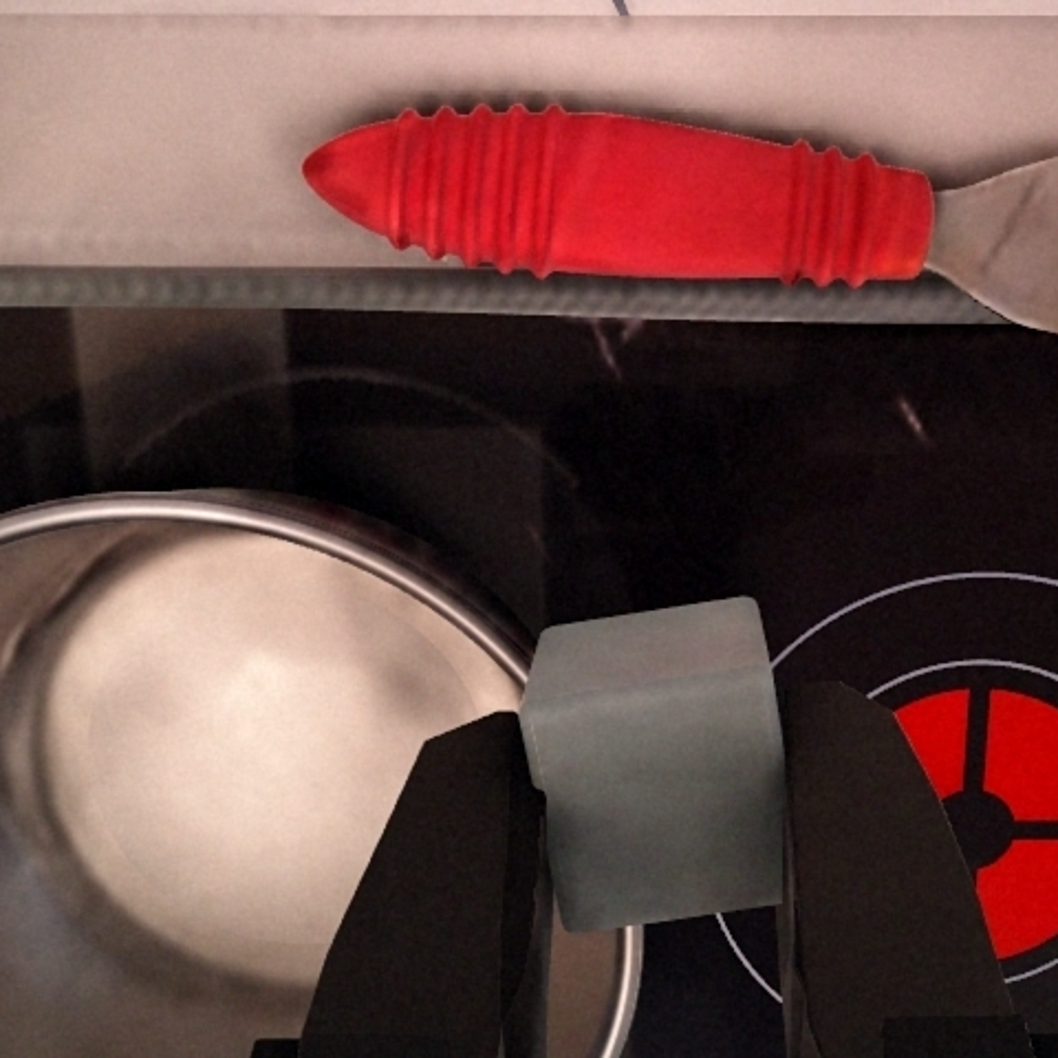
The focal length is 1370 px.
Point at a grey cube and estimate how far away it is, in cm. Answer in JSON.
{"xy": [697, 770], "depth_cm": 12.8}
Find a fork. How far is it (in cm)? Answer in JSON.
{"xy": [459, 170], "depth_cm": 19.4}
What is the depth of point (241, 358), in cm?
20.9
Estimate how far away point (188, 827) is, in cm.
23.0
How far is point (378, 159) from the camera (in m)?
0.193
